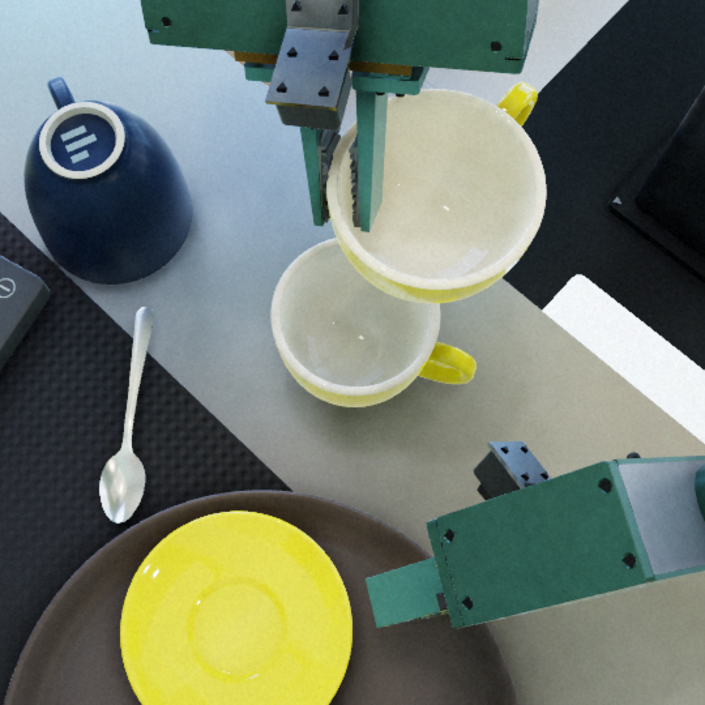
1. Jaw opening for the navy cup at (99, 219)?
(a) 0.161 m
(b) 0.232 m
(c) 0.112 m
(c) 0.112 m
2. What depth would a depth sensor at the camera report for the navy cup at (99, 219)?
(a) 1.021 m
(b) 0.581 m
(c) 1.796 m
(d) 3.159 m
(b) 0.581 m
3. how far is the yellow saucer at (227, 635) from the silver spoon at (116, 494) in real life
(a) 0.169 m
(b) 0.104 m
(b) 0.104 m
